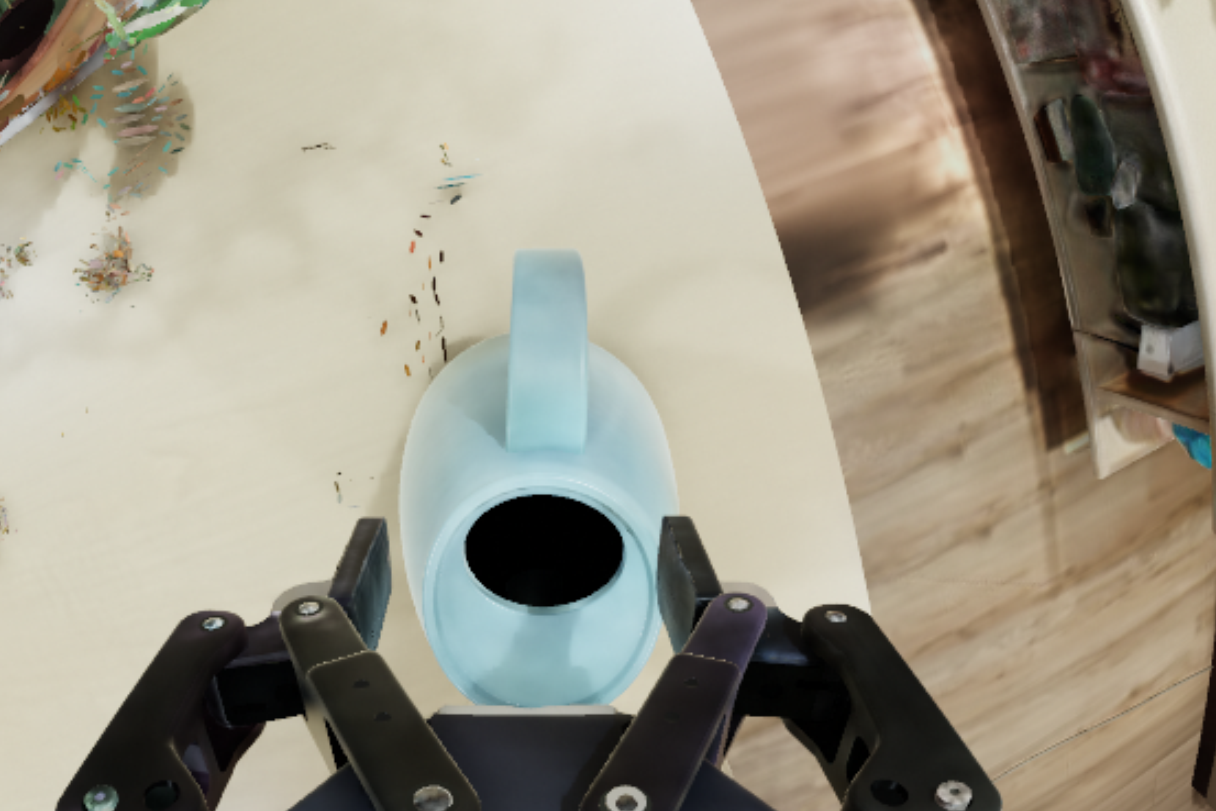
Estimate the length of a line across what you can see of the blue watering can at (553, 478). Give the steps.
Actual size ~ 10.9 cm
Opposite edges: (400, 478), (675, 478)
Apparent size = 675 - 400 = 275 px
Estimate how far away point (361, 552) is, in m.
0.164
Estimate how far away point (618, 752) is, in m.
0.102
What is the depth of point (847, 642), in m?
0.127
